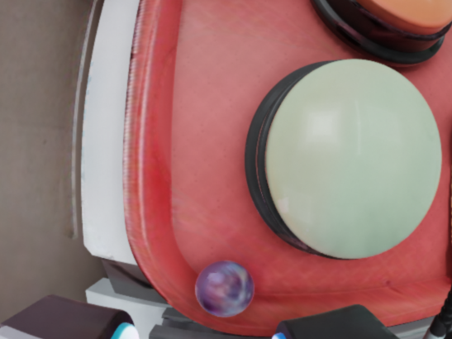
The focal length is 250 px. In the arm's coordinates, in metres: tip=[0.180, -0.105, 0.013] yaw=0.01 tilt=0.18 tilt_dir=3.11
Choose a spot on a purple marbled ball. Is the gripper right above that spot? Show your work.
Purple marbled ball: at (230, 295)
Spot straight below the gripper: (214, 299)
Offset right in the picture ≈ 0.005 m
Offset up in the picture ≈ 0.002 m
Picture right, in the arm's axes = (cos(yaw), sin(yaw)) = (cos(0.01), sin(0.01)) = (1.000, 0.010)
Picture up, in the arm's axes = (-sin(yaw), cos(yaw)) = (-0.010, 1.000)
Move = offset right × picture right + offset up × picture up = 0.005 × (1.000, 0.010) + 0.002 × (-0.010, 1.000) = (0.005, 0.002) m
Target = tip + move = (0.180, -0.105) + (0.005, 0.002) = (0.185, -0.103) m
Distance to move = √(0.005² + 0.002²) = 0.005 m
Lined up (within 0.02 m)? 0.005 < 0.02, so yes
